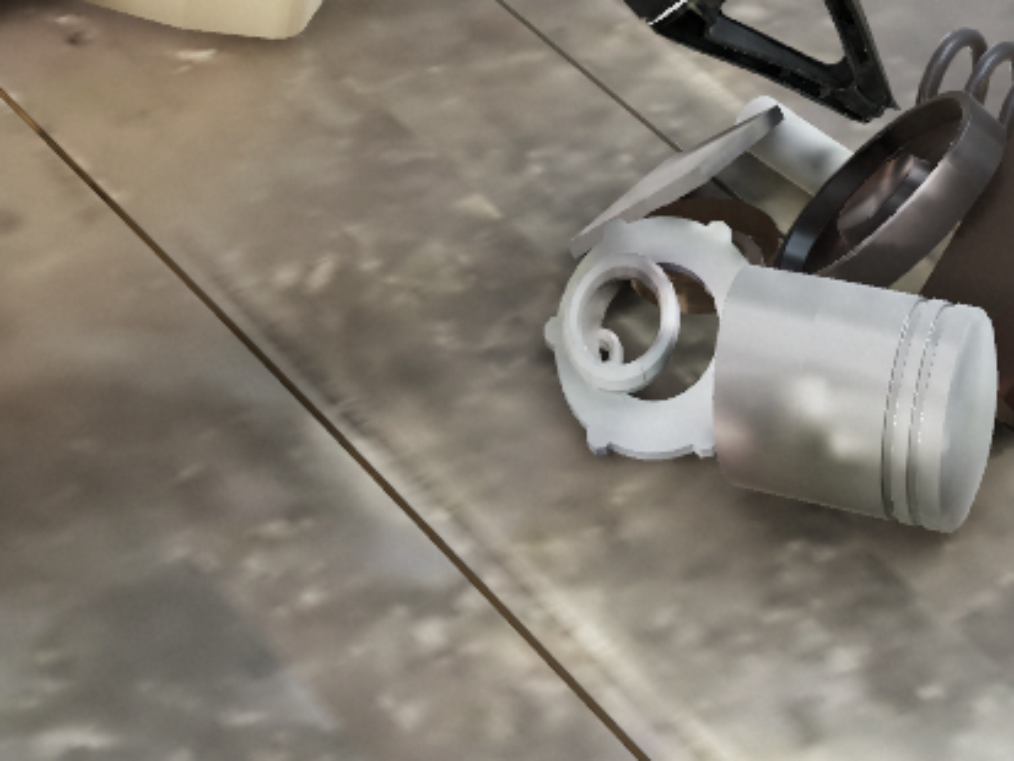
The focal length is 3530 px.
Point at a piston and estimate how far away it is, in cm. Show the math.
Location: (784, 408)
Edges: (714, 370), (994, 426)
Apparent span = √((994 − 714)² + (426 − 370)²) = 286 px
True span ≈ 8.6 cm
Distance from the camera = focal length × true span ÷ apparent span = 3530 × 8.6 ÷ 286 = 106.1 cm
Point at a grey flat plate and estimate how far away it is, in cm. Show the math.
Location: (656, 190)
Edges: (572, 239), (782, 112)
Apparent span = √((782 − 572)² + (239 − 112)²) = 245 px
True span ≈ 8.8 cm
Distance from the camera = focal length × true span ÷ apparent span = 3530 × 8.8 ÷ 245 = 126.8 cm
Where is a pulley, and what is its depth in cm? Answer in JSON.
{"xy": [867, 231], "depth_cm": 114.3}
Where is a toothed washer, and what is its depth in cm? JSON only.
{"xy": [592, 288], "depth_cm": 115.1}
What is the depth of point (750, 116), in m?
1.230
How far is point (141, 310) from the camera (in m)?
1.177
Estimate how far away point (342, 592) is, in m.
1.060
